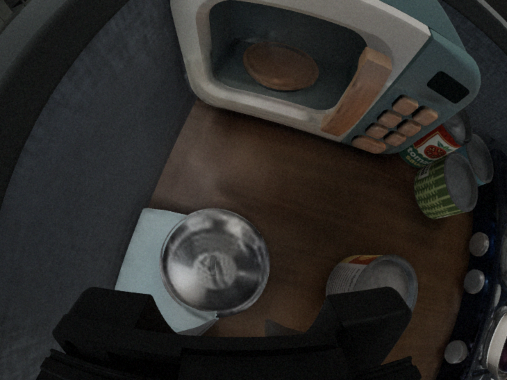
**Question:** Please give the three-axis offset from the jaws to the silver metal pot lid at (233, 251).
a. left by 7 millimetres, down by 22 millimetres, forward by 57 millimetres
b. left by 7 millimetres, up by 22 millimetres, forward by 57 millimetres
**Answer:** b

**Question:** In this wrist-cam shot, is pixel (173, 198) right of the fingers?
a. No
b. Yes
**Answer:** a

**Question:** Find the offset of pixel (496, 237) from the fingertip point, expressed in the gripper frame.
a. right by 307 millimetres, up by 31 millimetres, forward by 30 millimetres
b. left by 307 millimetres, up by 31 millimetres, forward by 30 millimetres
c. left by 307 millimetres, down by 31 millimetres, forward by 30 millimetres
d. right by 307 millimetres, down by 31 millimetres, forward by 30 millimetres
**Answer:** a

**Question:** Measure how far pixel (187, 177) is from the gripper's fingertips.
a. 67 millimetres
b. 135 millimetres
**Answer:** b

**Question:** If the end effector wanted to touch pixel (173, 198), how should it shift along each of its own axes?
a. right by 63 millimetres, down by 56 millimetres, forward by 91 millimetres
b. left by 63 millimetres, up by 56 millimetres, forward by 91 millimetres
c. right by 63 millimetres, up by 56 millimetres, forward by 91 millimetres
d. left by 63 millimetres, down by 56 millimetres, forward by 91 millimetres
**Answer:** b

